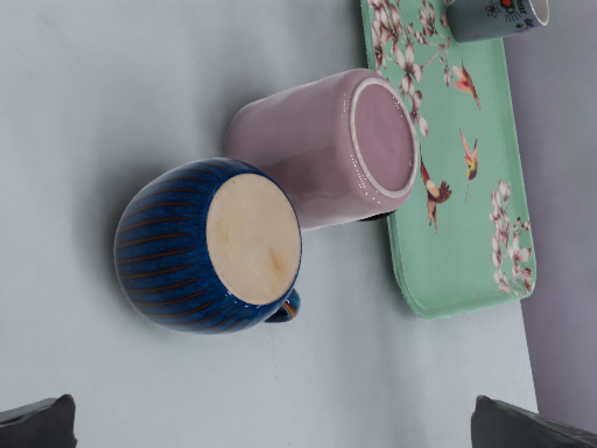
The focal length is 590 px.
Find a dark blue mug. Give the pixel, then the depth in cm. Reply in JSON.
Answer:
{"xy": [223, 224], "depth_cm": 26.2}

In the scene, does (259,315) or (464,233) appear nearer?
(259,315)

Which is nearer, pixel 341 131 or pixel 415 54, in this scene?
pixel 341 131

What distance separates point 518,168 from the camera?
701 millimetres

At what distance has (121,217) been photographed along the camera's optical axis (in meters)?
0.29

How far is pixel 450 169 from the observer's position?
0.59 m

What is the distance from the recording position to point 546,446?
9.2cm

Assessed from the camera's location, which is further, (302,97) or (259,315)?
(302,97)

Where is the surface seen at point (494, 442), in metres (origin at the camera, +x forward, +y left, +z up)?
(0.115, -0.038, -0.043)

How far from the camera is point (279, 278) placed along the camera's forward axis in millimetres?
285

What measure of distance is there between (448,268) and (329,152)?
0.28 meters

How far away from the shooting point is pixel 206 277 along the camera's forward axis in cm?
25.4

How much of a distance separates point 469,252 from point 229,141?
327 mm

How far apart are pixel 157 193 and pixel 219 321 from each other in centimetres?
6.5

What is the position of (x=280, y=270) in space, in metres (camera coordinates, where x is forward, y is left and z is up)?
(0.286, 0.009, -0.022)

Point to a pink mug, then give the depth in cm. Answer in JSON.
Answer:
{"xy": [336, 146], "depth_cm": 30.8}

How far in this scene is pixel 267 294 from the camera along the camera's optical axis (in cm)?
27.7

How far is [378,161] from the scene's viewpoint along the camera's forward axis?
332mm
